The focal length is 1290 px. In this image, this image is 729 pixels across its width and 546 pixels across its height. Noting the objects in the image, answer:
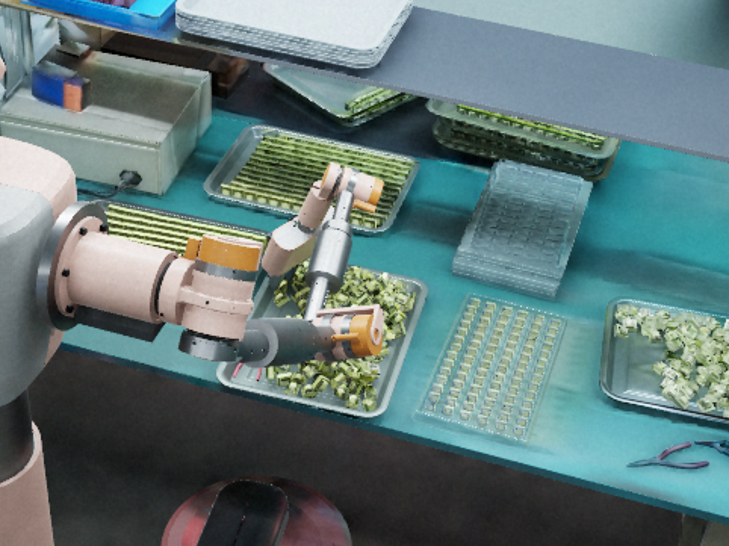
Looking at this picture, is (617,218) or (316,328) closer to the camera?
(316,328)

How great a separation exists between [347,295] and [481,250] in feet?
1.022

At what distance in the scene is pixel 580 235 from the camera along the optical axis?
2.614 metres

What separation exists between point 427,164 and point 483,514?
2.693 feet

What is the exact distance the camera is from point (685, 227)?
8.726 ft

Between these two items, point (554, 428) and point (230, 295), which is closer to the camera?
point (230, 295)

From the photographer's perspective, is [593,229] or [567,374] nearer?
[567,374]

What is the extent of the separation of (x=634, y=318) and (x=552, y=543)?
29.30 inches

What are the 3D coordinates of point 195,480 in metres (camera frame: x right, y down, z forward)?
(-0.388, 0.477, 2.996)

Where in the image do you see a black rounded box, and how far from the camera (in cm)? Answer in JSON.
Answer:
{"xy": [260, 521], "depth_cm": 225.0}

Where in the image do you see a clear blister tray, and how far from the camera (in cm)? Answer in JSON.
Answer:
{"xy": [431, 419], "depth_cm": 215.5}

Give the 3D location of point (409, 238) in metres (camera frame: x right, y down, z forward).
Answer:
(0.089, -0.069, 2.569)

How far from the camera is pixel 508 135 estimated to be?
9.055 feet

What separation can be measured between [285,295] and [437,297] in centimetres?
28.8

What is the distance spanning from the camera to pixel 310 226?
2.235 meters

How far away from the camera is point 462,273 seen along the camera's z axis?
8.103 feet

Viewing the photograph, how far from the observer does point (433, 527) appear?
9.606 ft

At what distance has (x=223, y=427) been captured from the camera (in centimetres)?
313.5

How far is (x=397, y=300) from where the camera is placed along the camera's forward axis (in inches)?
93.31
